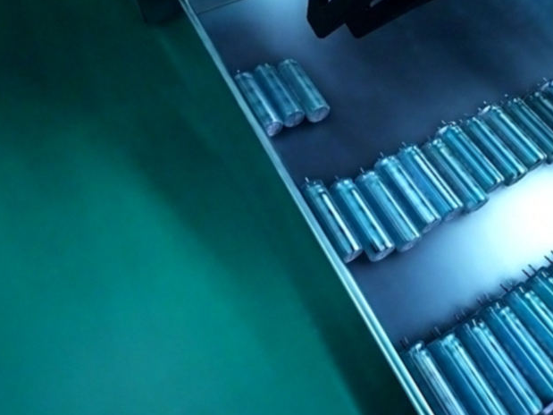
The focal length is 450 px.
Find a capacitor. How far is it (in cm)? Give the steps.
Pixel: (302, 85)
Edges: (283, 60), (322, 118)
Span in the image = sqrt((322 - 283)**2 + (118 - 60)**2) = 70 px
Actual span ~ 4.2 cm
Depth = focal length * actual span / span in the image = 450 * 4.2 / 70 = 27.0 cm
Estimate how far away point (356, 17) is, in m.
0.230
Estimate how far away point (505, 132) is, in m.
0.238
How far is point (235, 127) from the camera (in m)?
0.253
